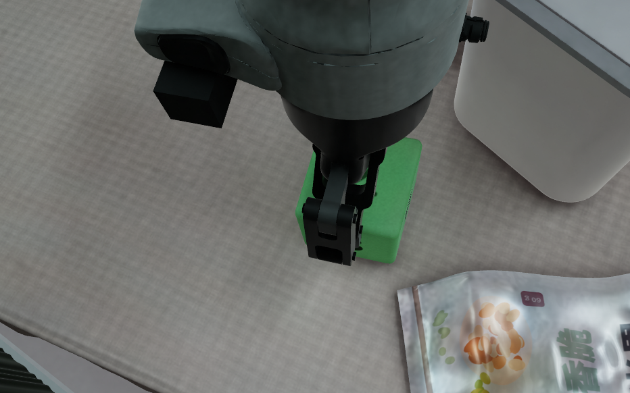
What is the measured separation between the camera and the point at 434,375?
16.29 inches

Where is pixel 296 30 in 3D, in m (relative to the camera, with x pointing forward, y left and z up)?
(0.195, 0.006, 0.054)

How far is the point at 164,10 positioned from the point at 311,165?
0.190 meters

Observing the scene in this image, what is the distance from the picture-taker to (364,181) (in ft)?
1.324

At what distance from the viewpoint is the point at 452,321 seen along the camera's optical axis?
1.364ft

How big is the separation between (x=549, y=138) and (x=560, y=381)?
0.514ft

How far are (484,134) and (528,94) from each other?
83 millimetres

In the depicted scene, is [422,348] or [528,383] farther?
[422,348]

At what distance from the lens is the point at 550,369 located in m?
0.392

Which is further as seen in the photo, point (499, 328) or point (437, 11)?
point (499, 328)

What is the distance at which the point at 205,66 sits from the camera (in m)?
0.250

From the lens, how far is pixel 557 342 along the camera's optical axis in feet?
1.305

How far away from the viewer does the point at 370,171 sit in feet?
1.061

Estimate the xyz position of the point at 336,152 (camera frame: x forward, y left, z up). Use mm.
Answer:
(289, -10, 21)

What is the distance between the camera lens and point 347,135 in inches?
10.59

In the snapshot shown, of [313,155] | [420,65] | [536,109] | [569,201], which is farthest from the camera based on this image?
[569,201]

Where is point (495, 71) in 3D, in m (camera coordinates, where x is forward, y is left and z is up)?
(0.392, -0.116, 0.081)

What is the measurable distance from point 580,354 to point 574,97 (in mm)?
168

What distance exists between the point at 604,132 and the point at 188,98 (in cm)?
23.9

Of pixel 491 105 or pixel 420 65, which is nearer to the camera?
pixel 420 65

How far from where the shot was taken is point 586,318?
0.404m

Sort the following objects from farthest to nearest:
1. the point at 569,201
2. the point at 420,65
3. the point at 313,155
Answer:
the point at 569,201 > the point at 313,155 > the point at 420,65

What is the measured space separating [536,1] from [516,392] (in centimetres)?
24.2
